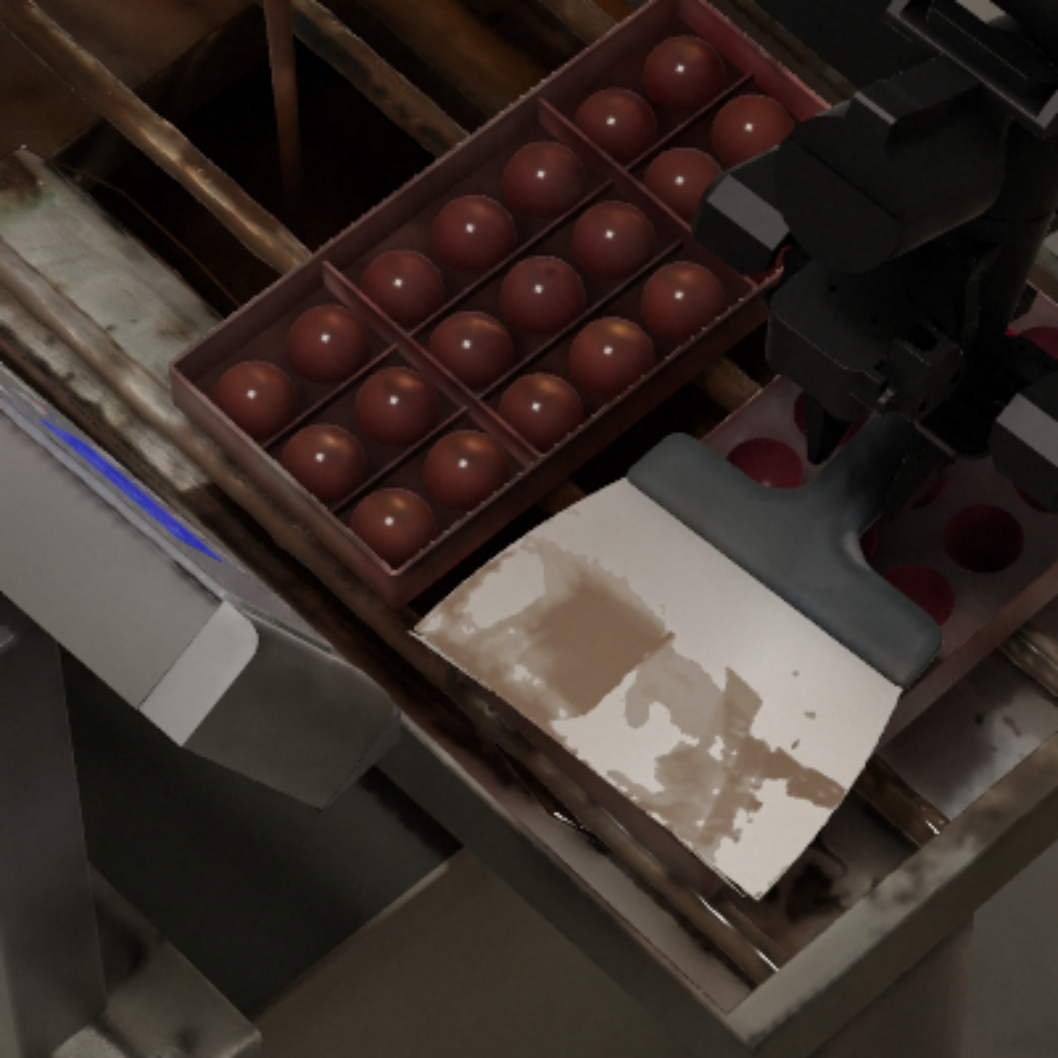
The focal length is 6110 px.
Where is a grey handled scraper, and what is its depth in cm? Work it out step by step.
Location: (718, 621)
Edges: (586, 767), (826, 464)
Size in pixels = √((826 - 586)² + (767 - 464)²) = 387 px
Actual size ≈ 15.0 cm
Distance = focal length × actual size / size in pixels = 6110 × 15.0 / 387 = 236.8 cm
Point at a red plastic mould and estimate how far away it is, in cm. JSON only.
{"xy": [492, 333], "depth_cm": 239.0}
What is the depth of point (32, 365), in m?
2.379
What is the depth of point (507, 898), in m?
2.423
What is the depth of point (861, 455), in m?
2.301
